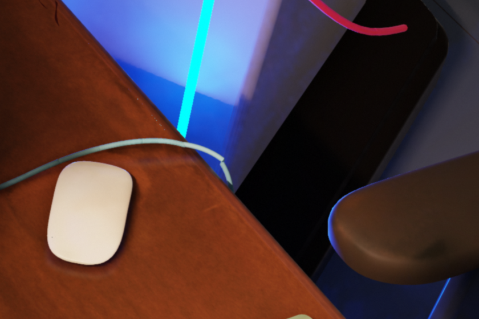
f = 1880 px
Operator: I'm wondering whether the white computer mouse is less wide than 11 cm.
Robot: Yes.
